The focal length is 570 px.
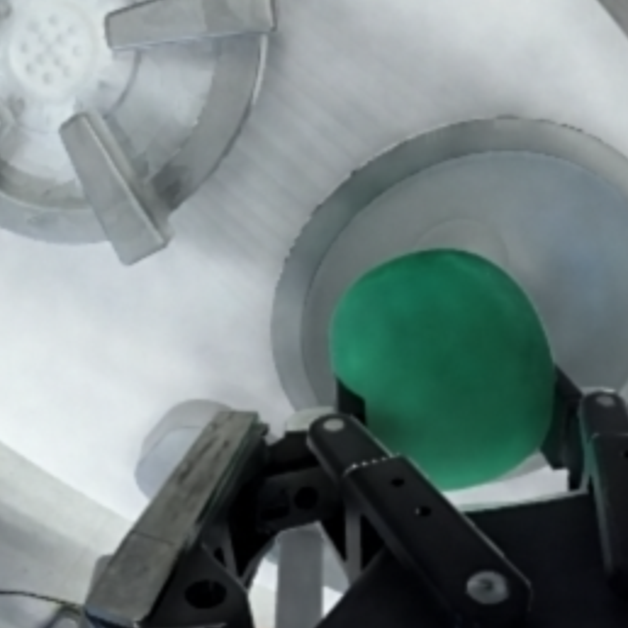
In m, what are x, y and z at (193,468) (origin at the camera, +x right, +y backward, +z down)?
(-0.022, -0.099, 0.028)

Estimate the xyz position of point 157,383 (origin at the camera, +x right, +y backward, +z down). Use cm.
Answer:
(-6.3, -22.3, 2.8)

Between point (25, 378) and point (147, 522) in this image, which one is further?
point (25, 378)

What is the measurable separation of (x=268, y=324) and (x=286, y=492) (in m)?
0.100

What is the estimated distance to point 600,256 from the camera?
0.227 metres

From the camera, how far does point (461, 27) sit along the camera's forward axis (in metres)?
0.156

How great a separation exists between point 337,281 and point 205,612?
0.178 meters

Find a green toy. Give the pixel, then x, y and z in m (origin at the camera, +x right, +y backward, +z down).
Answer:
[436,344], at (0.028, -0.127, 0.007)

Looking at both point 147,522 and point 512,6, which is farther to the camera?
point 512,6

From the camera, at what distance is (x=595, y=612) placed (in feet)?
0.216

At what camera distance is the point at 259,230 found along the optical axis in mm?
190

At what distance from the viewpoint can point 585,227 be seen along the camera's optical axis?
0.734ft

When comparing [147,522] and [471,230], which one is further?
[471,230]

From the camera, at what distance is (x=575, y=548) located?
8.0 centimetres

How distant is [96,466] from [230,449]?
0.174 m

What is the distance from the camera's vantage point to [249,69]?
0.153m

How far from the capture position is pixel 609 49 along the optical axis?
0.510ft

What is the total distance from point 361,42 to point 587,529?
0.145 meters
